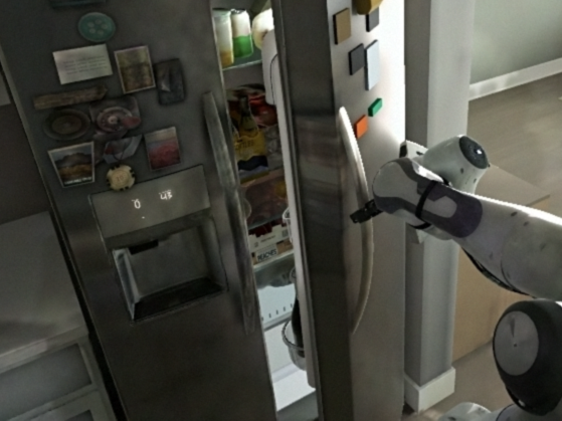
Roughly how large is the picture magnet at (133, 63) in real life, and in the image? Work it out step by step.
Physical size ~ 8.6 cm
Edges: (130, 48), (140, 90)
Apparent size = sqrt((140 - 130)**2 + (90 - 48)**2) = 43 px
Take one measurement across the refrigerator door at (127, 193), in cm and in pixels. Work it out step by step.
Physical size ~ 40.2 cm
Edges: (50, 205), (239, 176)
Apparent size = sqrt((239 - 50)**2 + (205 - 176)**2) = 191 px
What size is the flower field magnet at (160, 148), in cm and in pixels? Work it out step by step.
Physical size ~ 6.8 cm
Edges: (146, 151), (178, 145)
Apparent size = sqrt((178 - 146)**2 + (151 - 145)**2) = 33 px
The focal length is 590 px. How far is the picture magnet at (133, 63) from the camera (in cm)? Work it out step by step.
Depth = focal length * physical size / apparent size = 590 * 8.6 / 43 = 118.0 cm
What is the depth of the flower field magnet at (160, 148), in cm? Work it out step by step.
Depth = focal length * physical size / apparent size = 590 * 6.8 / 33 = 121.6 cm
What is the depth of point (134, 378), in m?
1.501
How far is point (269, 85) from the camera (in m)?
1.244
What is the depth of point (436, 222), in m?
0.841
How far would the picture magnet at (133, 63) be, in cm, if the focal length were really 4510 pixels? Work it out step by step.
Depth = focal length * physical size / apparent size = 4510 * 8.6 / 43 = 902.0 cm
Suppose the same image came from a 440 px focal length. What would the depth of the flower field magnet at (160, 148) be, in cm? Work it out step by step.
Depth = focal length * physical size / apparent size = 440 * 6.8 / 33 = 90.7 cm
